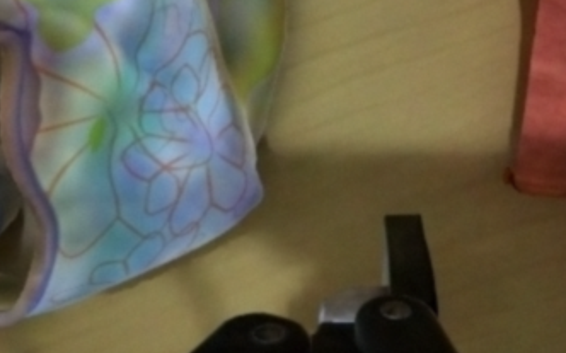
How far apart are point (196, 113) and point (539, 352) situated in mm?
181

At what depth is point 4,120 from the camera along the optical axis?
0.652 feet

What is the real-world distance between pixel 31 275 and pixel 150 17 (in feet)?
0.236

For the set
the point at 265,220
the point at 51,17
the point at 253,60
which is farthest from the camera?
the point at 265,220

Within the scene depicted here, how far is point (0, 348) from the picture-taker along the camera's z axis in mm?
355

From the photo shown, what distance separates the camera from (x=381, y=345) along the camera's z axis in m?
0.117

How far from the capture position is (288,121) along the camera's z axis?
0.313m

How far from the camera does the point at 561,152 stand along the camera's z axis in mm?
264

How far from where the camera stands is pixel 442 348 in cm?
11.6

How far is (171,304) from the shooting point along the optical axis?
1.125ft

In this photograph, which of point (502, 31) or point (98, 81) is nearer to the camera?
point (98, 81)

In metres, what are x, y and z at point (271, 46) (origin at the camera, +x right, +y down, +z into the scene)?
(-0.004, -0.043, 0.288)

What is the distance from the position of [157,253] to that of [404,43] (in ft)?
0.377

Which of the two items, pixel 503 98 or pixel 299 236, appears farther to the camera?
pixel 299 236

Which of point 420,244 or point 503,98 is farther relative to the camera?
point 503,98

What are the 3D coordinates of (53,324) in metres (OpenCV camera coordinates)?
(-0.091, 0.059, 0.350)

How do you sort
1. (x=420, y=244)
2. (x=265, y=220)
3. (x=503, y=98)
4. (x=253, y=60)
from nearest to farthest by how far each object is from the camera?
(x=420, y=244) < (x=253, y=60) < (x=503, y=98) < (x=265, y=220)

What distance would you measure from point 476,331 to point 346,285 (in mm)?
55

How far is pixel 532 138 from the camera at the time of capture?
267 millimetres

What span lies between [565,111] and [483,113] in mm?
48

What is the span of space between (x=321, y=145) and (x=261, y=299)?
6.8cm

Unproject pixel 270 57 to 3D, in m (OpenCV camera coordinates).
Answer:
(-0.004, -0.040, 0.290)

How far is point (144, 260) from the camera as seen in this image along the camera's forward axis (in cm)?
24.9
